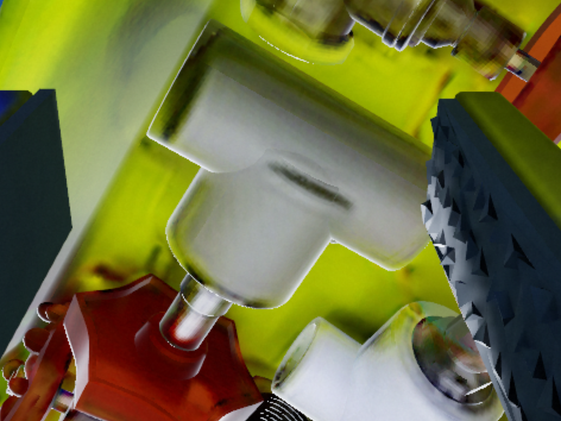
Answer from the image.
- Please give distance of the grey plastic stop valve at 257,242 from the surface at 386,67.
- about 0.057 m
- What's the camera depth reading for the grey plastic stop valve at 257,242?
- about 0.169 m
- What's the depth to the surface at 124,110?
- about 0.177 m
